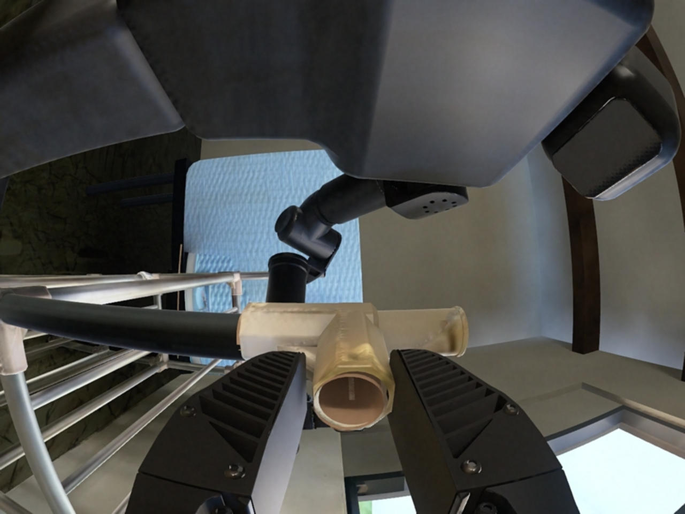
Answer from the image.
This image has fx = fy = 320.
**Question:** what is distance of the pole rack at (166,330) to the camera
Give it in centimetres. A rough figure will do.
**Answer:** 12 centimetres.

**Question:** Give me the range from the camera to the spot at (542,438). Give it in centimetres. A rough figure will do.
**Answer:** 5 centimetres.

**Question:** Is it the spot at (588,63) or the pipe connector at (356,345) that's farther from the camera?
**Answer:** The spot at (588,63).

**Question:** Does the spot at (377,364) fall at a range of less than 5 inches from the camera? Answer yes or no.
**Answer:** Yes.

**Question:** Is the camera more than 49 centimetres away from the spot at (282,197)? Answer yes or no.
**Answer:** Yes.

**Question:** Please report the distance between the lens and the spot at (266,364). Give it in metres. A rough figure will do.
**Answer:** 0.09 metres.

